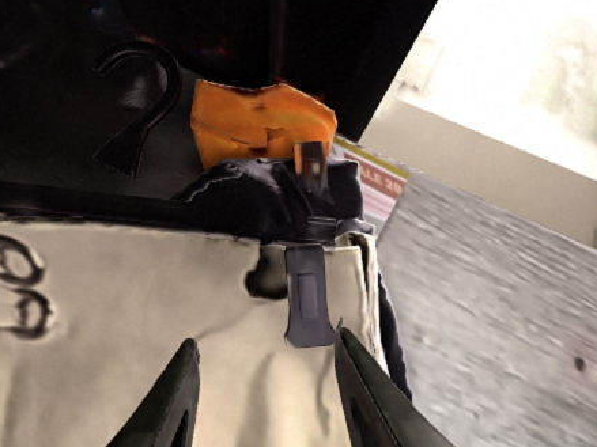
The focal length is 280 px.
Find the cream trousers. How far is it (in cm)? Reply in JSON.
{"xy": [371, 275], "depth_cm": 18.5}
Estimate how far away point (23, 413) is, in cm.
18.1
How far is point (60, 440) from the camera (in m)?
0.176
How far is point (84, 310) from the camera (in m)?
0.187
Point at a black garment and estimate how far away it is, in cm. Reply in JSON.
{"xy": [274, 215], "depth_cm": 17.1}
